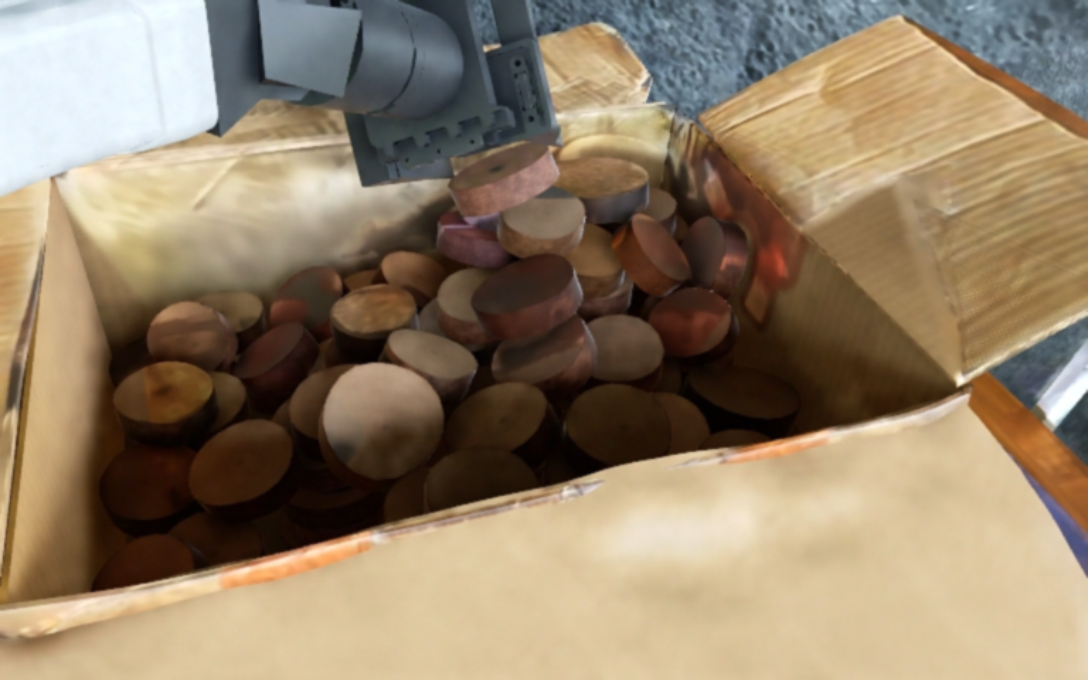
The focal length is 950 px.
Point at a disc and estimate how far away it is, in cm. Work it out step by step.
Position in the image: (534, 301)
Opposite edges: (477, 318), (576, 277)
Size in pixels = sqrt((576 - 477)^2 + (318 - 277)^2) = 107 px
True size ≈ 6.2 cm
Distance from the camera = focal length * true size / size in pixels = 950 * 6.2 / 107 = 55.0 cm
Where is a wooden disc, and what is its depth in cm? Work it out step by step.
Position in the image: (539, 167)
Opposite edges: (454, 201), (553, 159)
Size in pixels = sqrt((553 - 454)^2 + (201 - 159)^2) = 108 px
True size ≈ 6.7 cm
Distance from the camera = focal length * true size / size in pixels = 950 * 6.7 / 108 = 58.9 cm
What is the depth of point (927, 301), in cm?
47.6
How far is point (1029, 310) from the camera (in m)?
0.449
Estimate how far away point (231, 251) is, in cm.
63.7
